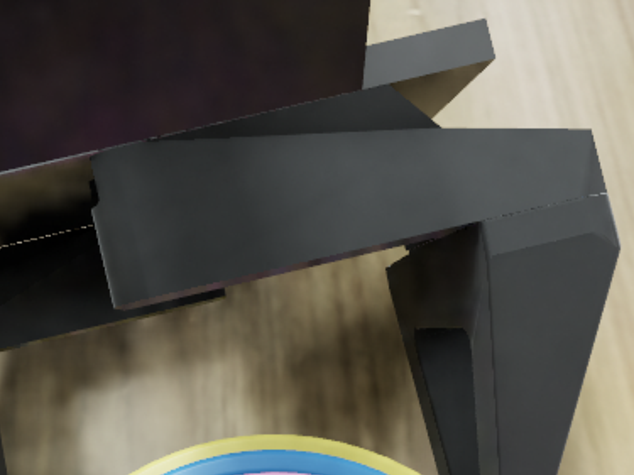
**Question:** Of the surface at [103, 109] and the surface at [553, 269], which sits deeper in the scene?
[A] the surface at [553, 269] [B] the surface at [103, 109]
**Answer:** A

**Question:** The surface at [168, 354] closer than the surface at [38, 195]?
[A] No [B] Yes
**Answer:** A

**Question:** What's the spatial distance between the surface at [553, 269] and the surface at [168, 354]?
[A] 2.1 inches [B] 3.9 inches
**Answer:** B

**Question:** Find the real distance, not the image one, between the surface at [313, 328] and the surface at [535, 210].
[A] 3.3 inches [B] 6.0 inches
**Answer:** A

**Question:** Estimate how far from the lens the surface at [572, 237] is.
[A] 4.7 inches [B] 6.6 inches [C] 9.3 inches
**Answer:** A

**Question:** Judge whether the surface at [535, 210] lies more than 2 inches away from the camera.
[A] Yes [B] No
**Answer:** A

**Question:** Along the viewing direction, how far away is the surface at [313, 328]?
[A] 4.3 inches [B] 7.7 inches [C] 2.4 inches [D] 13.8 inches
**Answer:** B

